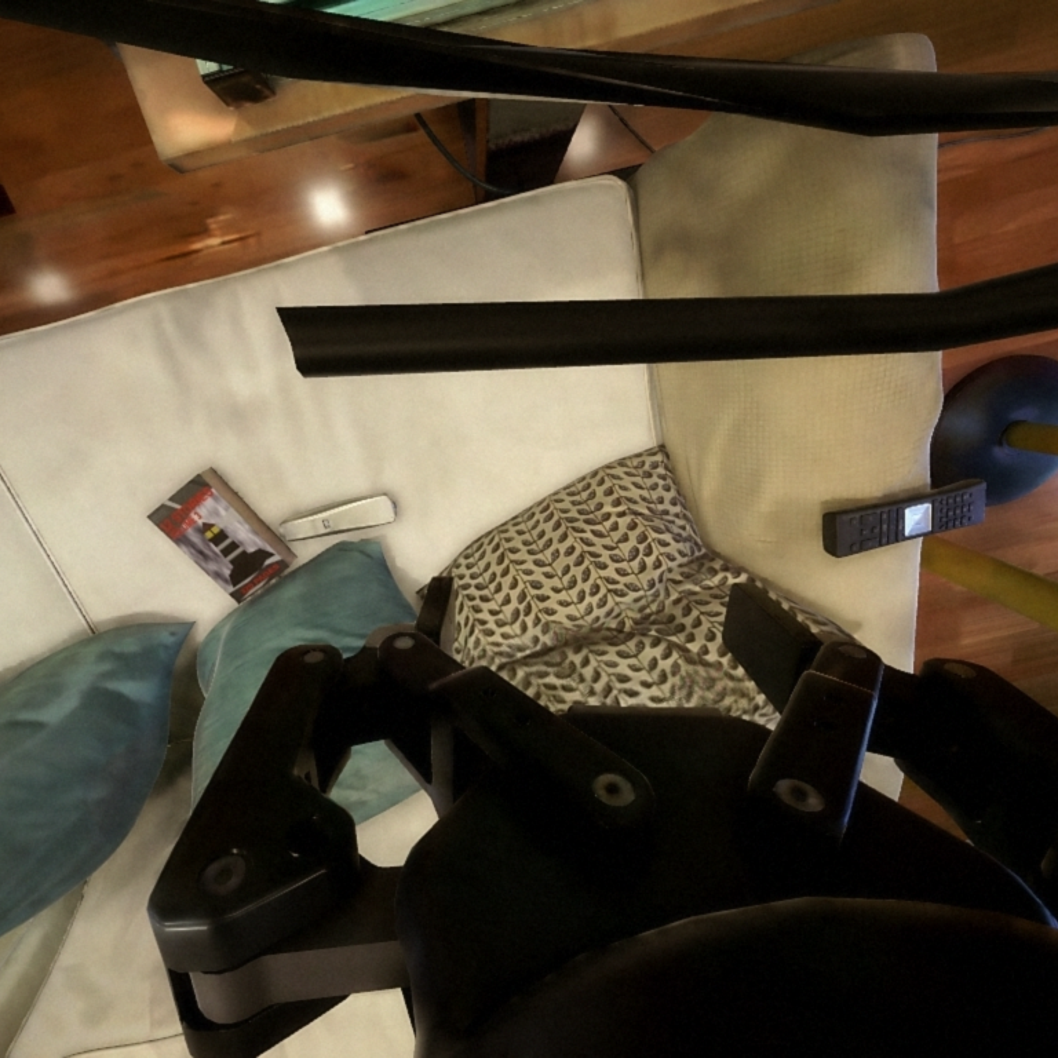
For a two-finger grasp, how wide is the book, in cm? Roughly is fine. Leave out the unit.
11
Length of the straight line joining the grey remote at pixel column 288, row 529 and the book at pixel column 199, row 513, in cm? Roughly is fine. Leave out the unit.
12
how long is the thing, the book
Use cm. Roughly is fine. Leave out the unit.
17
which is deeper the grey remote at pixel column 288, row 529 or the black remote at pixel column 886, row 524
grey remote
